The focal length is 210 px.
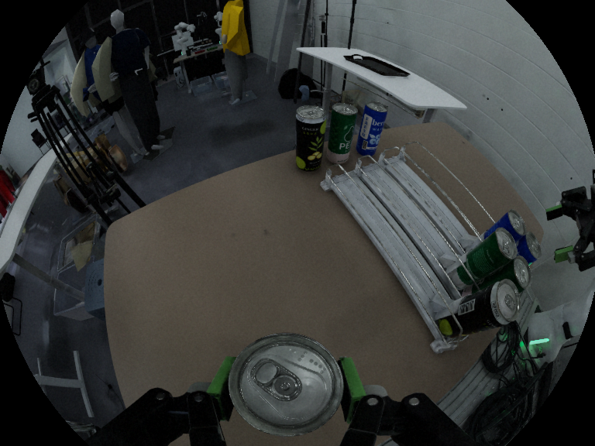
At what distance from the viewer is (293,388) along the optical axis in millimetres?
77

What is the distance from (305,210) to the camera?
389 millimetres

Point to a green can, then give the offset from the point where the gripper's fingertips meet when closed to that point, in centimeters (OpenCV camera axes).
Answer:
[494, 251], offset (27.2, -5.4, 8.0)

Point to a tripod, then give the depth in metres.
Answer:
(108,198), 0.777 metres

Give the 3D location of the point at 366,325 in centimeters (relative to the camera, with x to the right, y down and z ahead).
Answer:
(10.2, 15.2, 27.6)

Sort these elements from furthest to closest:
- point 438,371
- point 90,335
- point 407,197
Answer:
point 90,335 > point 407,197 > point 438,371

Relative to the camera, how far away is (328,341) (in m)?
0.265

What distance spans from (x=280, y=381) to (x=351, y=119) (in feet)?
1.336

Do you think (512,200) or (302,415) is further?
(512,200)

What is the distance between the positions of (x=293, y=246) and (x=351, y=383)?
0.895ft

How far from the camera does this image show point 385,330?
0.885ft

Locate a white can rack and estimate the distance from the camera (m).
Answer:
[345, 186], 0.408 m

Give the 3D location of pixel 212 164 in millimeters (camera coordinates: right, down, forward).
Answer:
(-792, -546, 1804)

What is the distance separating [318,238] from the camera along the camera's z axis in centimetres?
35.7

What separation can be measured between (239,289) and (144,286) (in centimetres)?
18.8

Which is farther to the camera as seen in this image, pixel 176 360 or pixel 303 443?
pixel 176 360

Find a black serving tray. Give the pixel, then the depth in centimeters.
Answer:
(373, 63), 109.7 centimeters

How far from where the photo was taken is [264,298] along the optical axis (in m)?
0.300

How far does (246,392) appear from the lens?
0.248 feet

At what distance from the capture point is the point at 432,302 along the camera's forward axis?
270 millimetres

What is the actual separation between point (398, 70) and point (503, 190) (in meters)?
1.072
